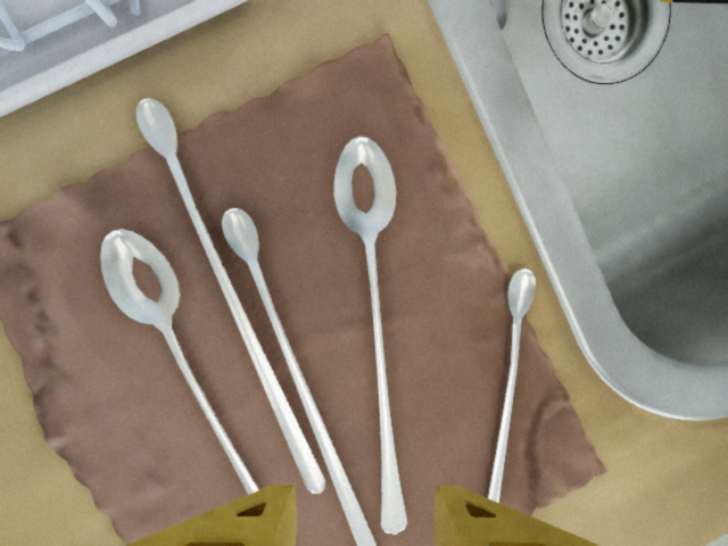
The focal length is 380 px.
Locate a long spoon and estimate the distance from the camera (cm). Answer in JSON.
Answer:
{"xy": [126, 249], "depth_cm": 16.9}

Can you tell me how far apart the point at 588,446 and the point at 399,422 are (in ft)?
0.34

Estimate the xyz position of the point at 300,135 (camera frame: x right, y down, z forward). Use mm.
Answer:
(-28, -61, 172)

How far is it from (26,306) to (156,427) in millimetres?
76

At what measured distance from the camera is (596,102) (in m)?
0.35

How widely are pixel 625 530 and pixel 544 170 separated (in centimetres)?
20.4

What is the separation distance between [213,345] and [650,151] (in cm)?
40.9

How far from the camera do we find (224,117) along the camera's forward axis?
0.550 ft

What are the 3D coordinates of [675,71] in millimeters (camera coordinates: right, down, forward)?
(287, -186, 355)

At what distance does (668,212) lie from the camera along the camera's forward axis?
1.194 feet

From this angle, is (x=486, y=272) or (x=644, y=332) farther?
(x=644, y=332)

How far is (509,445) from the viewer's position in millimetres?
199

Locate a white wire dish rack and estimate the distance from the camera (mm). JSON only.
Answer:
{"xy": [63, 21], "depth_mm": 142}

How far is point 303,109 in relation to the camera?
171 mm

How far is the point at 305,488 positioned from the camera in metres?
0.19

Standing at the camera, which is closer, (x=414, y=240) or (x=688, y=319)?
(x=414, y=240)

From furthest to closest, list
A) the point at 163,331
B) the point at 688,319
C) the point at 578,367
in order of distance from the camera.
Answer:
the point at 688,319 → the point at 578,367 → the point at 163,331

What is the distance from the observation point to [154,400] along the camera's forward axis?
177mm

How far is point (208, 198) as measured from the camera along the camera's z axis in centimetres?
17.1
